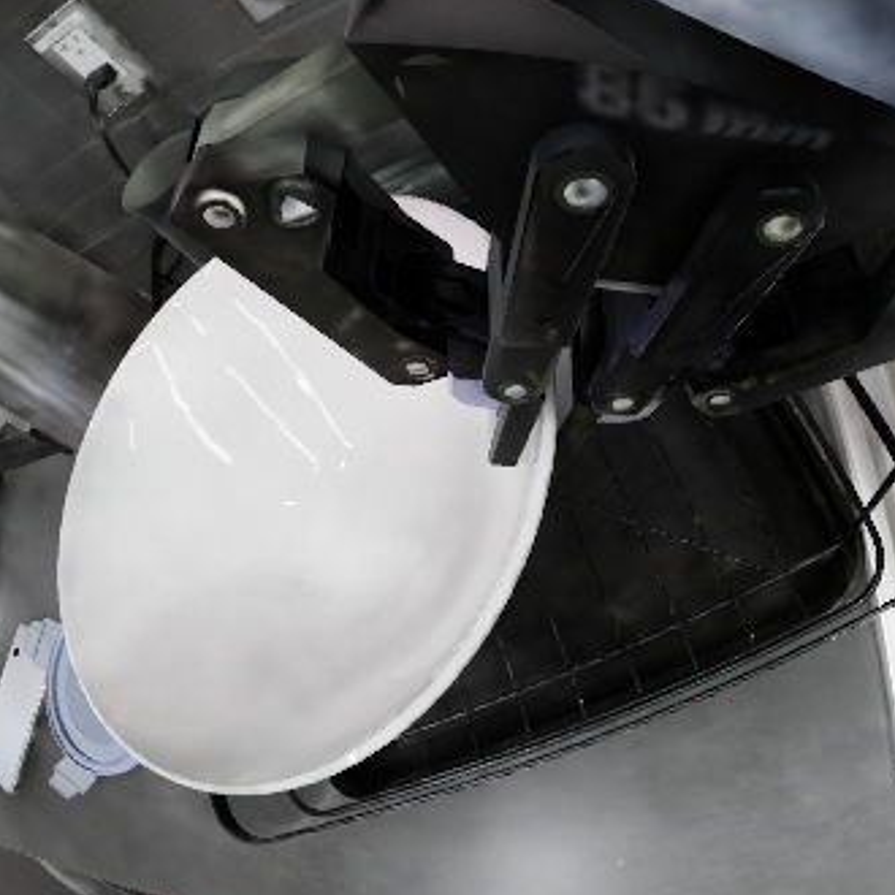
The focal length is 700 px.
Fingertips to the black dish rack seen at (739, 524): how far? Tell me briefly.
The fingertips are 20.2 centimetres from the black dish rack.
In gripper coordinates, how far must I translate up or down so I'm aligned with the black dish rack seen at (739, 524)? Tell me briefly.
Move the gripper 2.2 centimetres up.
